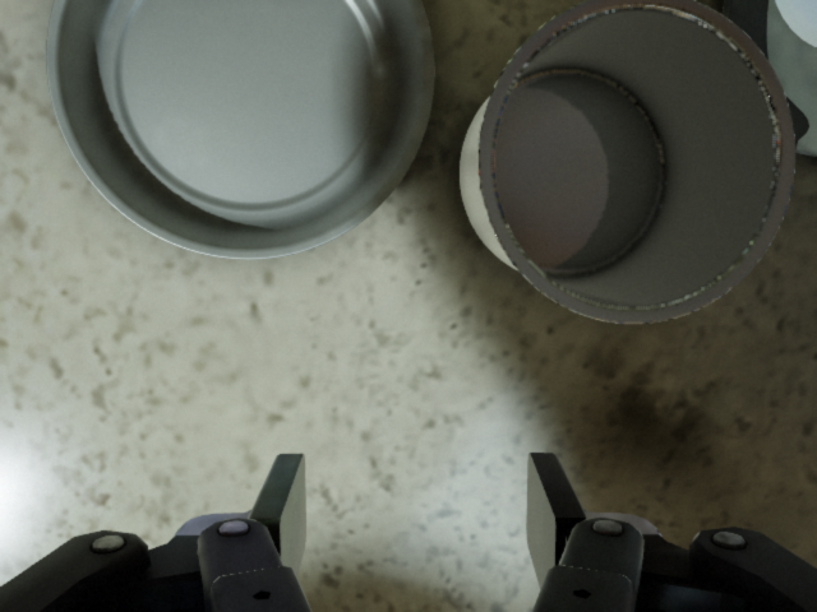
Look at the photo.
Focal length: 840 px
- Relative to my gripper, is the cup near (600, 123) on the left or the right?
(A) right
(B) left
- A
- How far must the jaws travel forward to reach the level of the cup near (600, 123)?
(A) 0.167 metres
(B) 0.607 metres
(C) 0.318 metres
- A
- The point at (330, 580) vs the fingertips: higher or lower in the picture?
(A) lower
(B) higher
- A
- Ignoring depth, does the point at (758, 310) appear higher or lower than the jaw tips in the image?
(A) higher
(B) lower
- A
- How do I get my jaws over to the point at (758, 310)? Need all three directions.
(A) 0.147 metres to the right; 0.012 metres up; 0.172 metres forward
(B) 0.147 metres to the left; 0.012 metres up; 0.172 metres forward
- A
